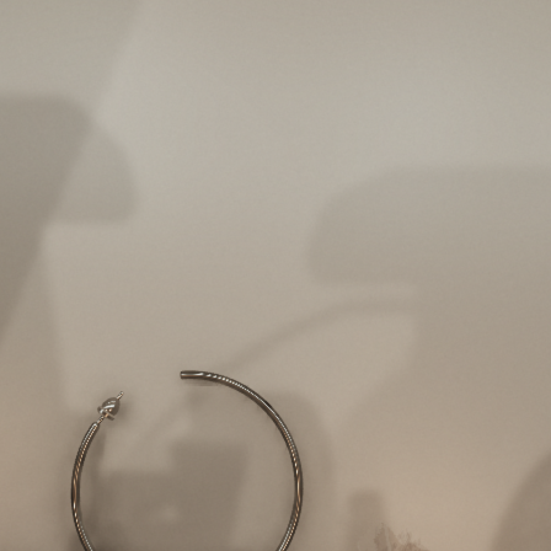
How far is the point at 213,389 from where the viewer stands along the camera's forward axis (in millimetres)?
135

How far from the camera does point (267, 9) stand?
150mm

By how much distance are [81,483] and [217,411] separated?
0.04m

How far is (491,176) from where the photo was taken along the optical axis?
14.9 cm

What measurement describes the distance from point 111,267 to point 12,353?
3.2cm

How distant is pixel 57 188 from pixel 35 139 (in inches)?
0.54

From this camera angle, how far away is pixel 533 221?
148 mm

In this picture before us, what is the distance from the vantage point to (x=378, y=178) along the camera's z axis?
14.6 centimetres

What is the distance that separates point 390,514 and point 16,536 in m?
0.09

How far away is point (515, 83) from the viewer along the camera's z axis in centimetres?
15.3

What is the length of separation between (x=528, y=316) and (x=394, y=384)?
3.7cm

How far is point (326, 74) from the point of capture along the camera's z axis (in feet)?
0.49

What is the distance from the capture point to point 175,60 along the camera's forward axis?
146mm

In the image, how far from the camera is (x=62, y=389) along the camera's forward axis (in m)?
0.13

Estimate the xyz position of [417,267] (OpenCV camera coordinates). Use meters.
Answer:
(0.035, -0.002, 0.144)

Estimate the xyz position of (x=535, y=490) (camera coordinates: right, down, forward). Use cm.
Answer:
(6.2, 5.2, 13.8)

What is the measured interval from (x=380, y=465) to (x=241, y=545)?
3.8 centimetres

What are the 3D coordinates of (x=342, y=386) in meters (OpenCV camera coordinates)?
(0.016, 0.027, 0.138)
